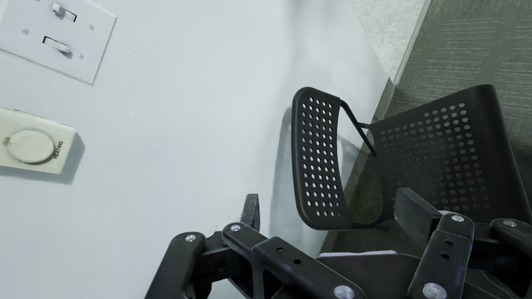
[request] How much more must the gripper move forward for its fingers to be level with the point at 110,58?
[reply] 29.0 cm
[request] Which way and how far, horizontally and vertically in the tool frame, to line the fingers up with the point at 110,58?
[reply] 30.0 cm to the left / 11.0 cm up
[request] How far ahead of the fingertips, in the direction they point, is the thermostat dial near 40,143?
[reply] 18.3 cm
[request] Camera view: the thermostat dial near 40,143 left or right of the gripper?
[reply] Left
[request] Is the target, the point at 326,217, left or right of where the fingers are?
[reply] Right
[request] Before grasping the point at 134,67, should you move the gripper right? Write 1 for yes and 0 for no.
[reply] 0
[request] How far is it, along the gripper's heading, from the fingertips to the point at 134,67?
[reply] 31.4 cm
